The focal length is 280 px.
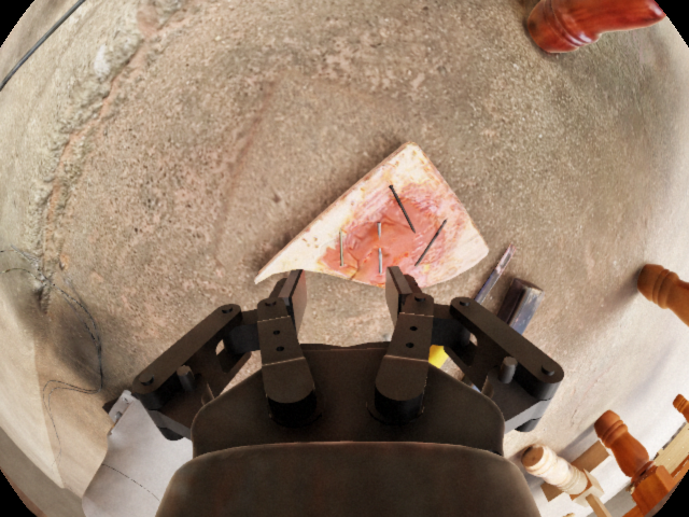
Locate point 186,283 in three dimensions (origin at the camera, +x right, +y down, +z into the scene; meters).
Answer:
(-0.181, 0.029, 0.284)

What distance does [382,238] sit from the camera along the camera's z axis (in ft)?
0.775

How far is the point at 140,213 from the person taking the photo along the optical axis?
253 mm

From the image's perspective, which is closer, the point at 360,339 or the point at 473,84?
the point at 473,84

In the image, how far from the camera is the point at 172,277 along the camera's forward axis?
0.281 m

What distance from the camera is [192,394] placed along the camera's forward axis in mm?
72

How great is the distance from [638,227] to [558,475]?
54.8 centimetres

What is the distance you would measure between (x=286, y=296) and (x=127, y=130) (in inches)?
11.07

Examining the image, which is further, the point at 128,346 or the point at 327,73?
the point at 128,346

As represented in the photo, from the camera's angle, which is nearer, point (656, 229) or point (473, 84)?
point (473, 84)

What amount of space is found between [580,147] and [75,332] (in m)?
0.801

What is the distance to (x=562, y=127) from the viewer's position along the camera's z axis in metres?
0.225

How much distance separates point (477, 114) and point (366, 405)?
273mm

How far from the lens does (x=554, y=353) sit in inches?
12.83

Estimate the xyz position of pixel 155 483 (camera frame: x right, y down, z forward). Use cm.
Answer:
(-27.7, 32.9, 24.4)

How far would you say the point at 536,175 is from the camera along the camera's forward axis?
244 mm

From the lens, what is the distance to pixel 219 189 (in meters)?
0.249
